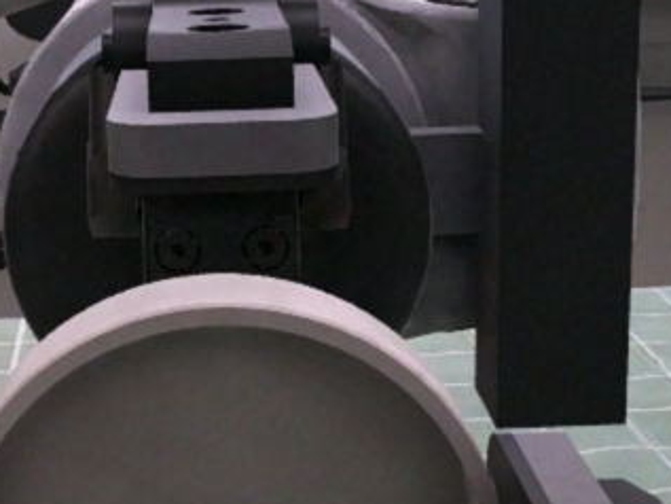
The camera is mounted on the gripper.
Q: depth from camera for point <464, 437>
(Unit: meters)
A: Depth: 0.147m.
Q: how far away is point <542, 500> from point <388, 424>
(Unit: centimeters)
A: Estimated: 2.5cm.
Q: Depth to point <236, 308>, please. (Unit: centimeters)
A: Depth: 14.2cm.
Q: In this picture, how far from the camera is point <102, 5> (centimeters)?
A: About 30.9cm.
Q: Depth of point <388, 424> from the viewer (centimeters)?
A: About 15.7cm from the camera.
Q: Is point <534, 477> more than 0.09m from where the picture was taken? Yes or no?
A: yes
